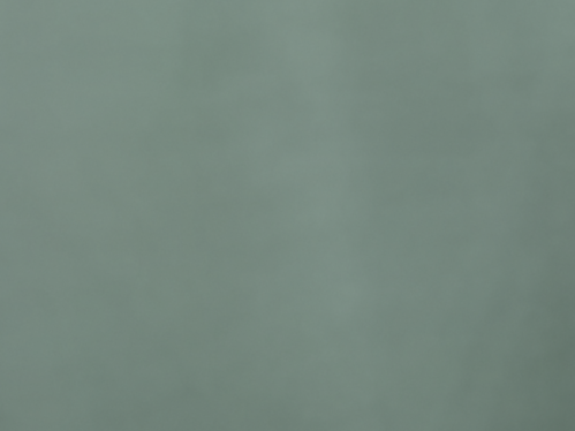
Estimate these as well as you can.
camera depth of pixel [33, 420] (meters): 0.153
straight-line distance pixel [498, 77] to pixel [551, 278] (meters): 0.025
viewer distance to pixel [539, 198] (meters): 0.148
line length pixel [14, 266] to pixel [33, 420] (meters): 0.018
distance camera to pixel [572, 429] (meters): 0.149
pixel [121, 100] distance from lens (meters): 0.151
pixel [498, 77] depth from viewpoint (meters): 0.148
